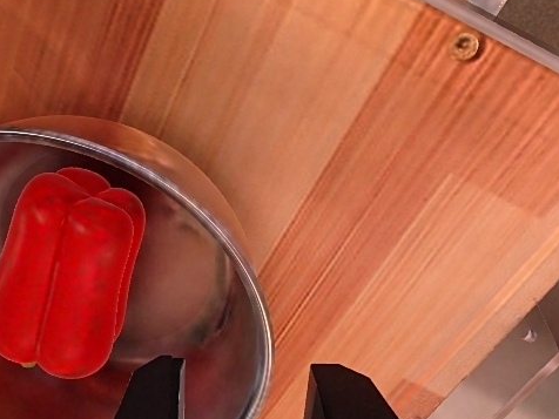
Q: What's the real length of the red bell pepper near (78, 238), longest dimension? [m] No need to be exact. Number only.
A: 0.06
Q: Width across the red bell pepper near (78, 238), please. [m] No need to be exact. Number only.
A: 0.04
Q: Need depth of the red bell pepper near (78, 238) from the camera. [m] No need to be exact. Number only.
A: 0.16
